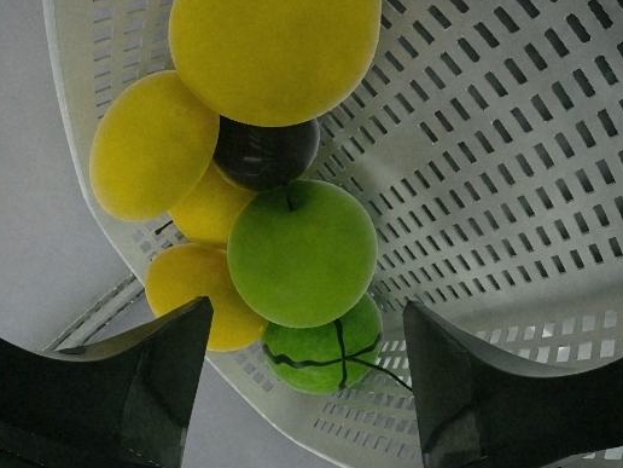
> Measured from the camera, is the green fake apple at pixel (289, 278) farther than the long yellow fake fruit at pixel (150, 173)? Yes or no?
Yes
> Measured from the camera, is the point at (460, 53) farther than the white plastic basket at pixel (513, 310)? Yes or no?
No
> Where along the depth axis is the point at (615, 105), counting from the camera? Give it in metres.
0.084
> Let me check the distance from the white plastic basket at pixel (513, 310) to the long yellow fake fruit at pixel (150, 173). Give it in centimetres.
17.5
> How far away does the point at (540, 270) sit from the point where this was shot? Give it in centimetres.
14.8
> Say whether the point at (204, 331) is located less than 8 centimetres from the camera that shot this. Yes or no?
No
